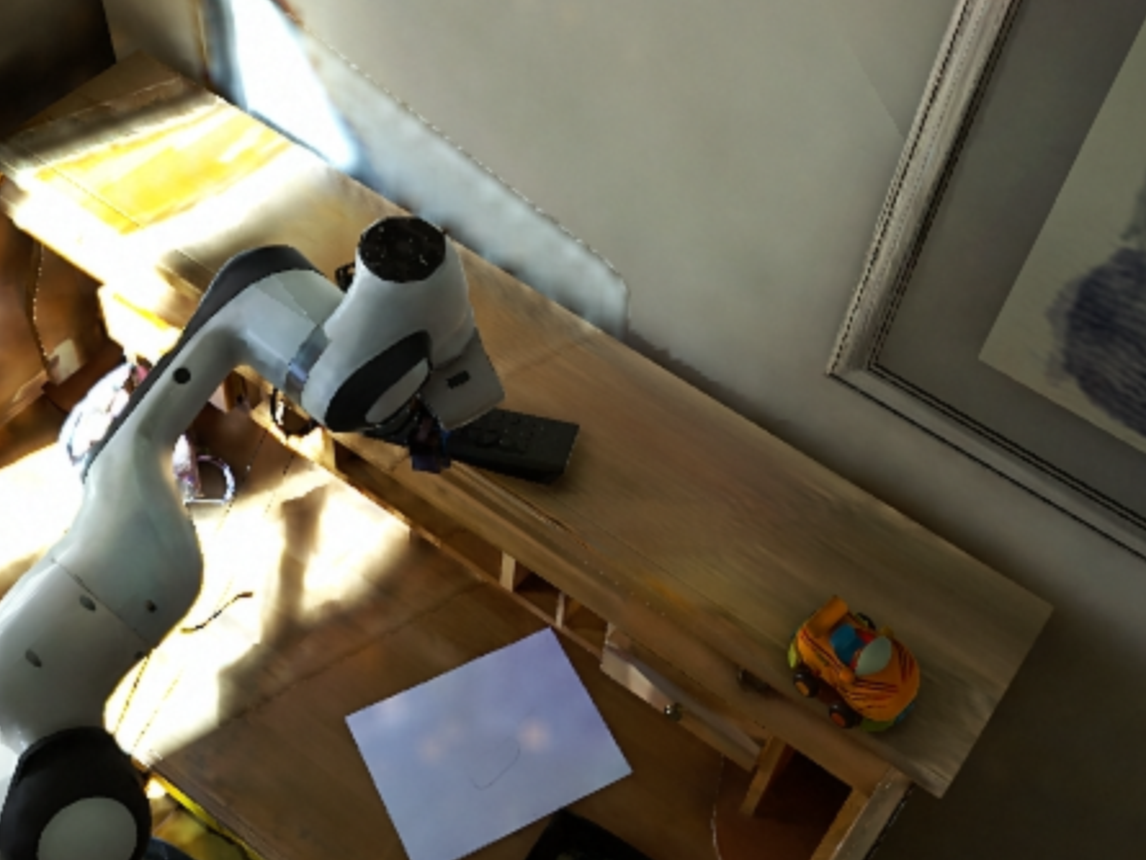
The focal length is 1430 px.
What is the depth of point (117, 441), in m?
1.102
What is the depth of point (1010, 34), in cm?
105.6
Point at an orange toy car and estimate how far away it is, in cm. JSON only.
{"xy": [871, 673], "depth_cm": 128.7}
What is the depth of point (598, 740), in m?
1.732
